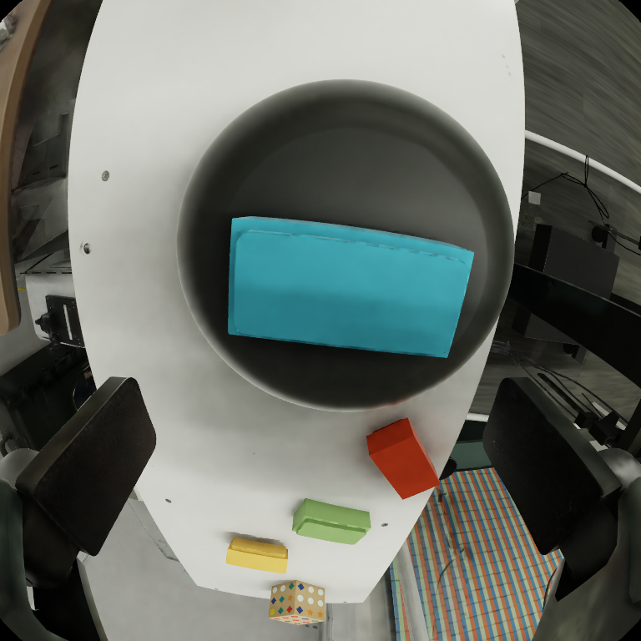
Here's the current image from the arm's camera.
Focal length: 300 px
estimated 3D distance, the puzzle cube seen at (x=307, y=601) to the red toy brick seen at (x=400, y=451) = 329 millimetres.
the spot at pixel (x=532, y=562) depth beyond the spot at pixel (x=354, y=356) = 521 millimetres.
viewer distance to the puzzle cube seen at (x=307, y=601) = 288 millimetres.
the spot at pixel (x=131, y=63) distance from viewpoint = 114 millimetres.
